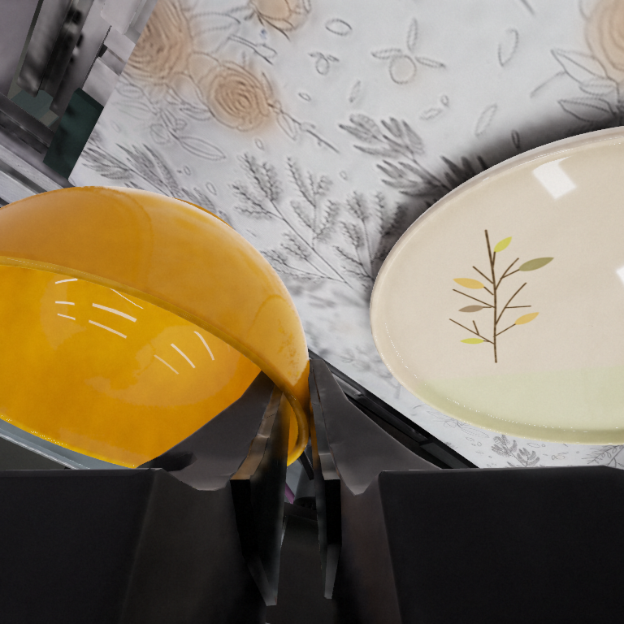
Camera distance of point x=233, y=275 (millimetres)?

110 millimetres.

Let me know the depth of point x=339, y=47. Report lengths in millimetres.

166 millimetres.

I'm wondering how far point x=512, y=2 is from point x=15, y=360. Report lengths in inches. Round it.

8 inches.

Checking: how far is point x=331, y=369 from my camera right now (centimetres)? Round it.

34 centimetres.

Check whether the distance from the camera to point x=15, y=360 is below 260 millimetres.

Yes.

